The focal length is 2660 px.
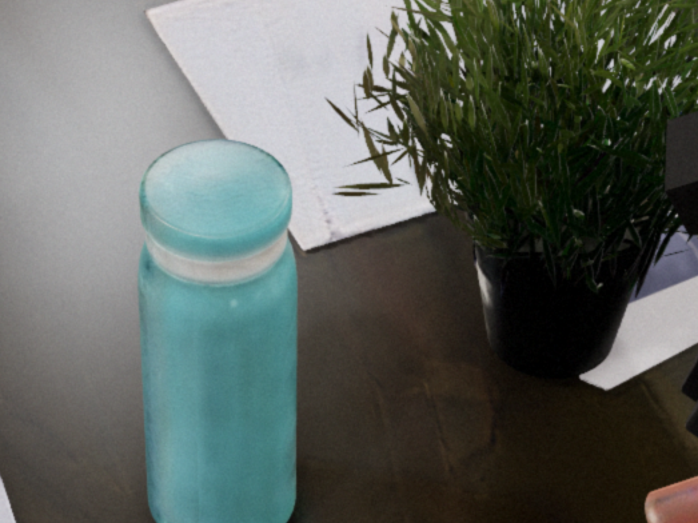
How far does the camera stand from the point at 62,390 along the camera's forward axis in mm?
1303

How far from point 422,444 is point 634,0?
23.6 centimetres

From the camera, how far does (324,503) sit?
1.252 m

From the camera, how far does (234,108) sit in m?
1.460

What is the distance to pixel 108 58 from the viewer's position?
4.906ft

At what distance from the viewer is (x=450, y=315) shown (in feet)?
4.421

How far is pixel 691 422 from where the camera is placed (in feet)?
3.562

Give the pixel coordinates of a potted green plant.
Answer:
[578, 203]

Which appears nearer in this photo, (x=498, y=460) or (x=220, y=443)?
(x=220, y=443)

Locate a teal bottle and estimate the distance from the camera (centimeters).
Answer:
(218, 423), 116.6 centimeters

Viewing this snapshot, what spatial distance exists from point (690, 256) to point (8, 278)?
1.156 ft

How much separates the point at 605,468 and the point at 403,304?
0.146 meters

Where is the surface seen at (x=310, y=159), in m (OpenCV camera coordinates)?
(-0.021, -0.055, 1.430)

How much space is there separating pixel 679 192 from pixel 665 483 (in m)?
0.303

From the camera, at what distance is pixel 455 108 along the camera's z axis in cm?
116.6

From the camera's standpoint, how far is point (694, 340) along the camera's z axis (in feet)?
4.377

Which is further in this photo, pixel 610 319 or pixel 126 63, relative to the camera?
pixel 126 63

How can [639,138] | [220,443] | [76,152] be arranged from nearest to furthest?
[220,443], [639,138], [76,152]

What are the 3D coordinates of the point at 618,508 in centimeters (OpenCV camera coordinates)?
(12.7, 11.7, 125.3)
